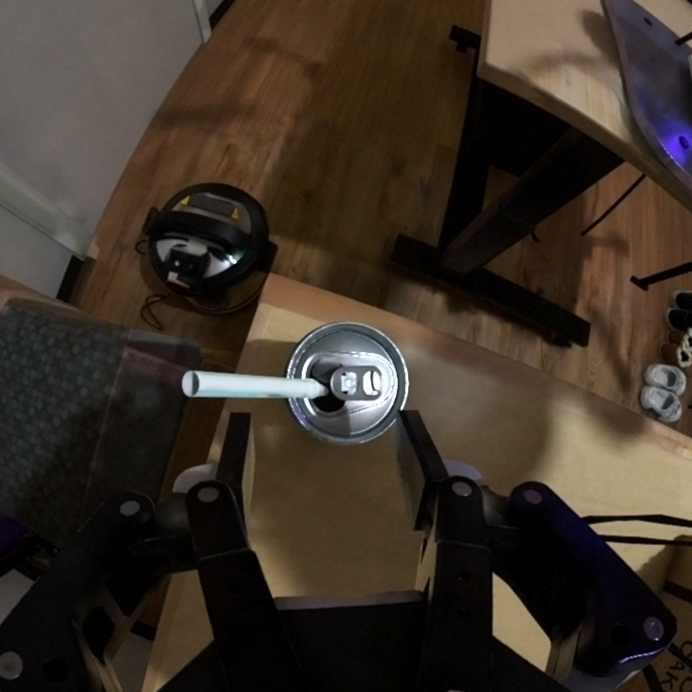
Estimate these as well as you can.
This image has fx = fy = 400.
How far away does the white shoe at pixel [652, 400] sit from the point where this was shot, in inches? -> Roughly 43.9in from the viewpoint.
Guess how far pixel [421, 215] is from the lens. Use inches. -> 44.2in from the camera.
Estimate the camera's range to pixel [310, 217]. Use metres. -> Approximately 1.078m.
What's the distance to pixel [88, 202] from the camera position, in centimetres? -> 90.0cm, roughly.
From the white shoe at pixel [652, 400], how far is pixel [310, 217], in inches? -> Best guess: 51.1in.
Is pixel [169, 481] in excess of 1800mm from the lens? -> No.
